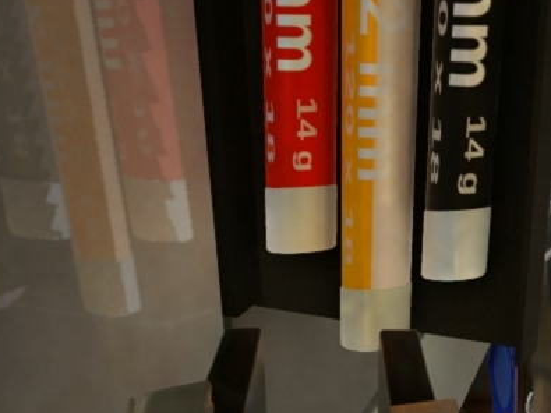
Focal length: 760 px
Q1. Looking at the gripper, is the black marker @ (459, 223) off to its left or its right? Answer in a sentence.
A1. To reach the black marker @ (459, 223), the hand has to go right.

Q2. How far does the hand need to go straight ahead to be even with the black marker @ (459, 223), in m? Answer in a sentence.
A2. The fingertips would come level with the black marker @ (459, 223) after a forward move of 0.030 metres.

Q3. If I'm looking through this camera, how far away is the orange marker @ (385, 173), in m? Answer in a sentence.
A3. The camera's distance to the orange marker @ (385, 173) comes out to 0.169 metres.

Q4. What's the depth to the red marker @ (300, 71), in m? Answer in a sentence.
A4. The camera depth at the red marker @ (300, 71) is 0.168 metres.

